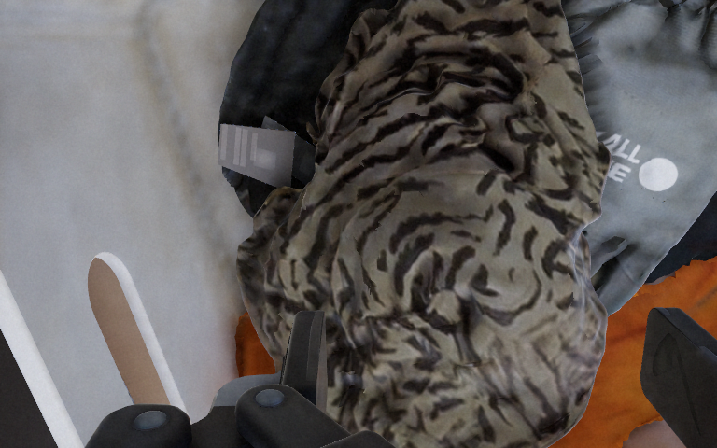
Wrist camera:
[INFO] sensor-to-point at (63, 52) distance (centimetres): 23.7
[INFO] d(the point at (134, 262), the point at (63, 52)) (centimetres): 7.7
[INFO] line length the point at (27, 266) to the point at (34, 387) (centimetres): 3.3
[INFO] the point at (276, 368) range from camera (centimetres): 28.9
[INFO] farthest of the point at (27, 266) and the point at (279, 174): point at (279, 174)
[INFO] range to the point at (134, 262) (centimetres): 25.1
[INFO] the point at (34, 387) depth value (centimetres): 18.5
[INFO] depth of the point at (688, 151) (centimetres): 26.4
